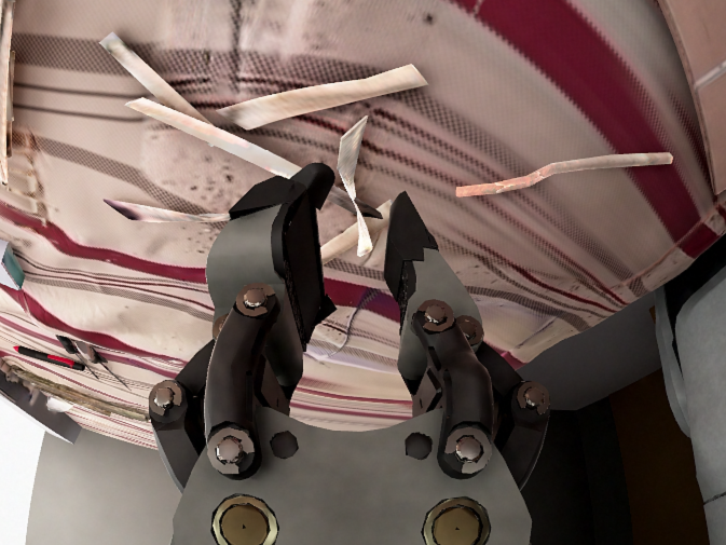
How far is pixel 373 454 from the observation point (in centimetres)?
6.6

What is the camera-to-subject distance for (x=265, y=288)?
81mm

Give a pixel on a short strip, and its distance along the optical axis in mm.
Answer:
(351,153), 149 mm

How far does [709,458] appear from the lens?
0.650 ft

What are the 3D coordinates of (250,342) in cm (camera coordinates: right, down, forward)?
(-2.3, 1.4, 7.3)

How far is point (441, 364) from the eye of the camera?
0.078 m

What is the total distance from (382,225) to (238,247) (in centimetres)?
10.7

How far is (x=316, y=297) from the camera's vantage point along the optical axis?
0.417 feet

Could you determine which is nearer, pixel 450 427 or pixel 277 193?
pixel 450 427

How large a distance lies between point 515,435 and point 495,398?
16mm

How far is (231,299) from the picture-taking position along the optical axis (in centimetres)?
9.2

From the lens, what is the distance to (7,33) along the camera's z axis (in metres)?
0.074

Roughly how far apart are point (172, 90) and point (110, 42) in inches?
1.31

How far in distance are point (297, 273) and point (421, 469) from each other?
60 mm

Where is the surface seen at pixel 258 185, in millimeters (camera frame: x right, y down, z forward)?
(-26, -22, 90)

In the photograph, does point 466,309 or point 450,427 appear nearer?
point 450,427

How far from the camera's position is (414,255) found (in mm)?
107

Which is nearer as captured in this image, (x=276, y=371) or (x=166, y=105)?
(x=276, y=371)
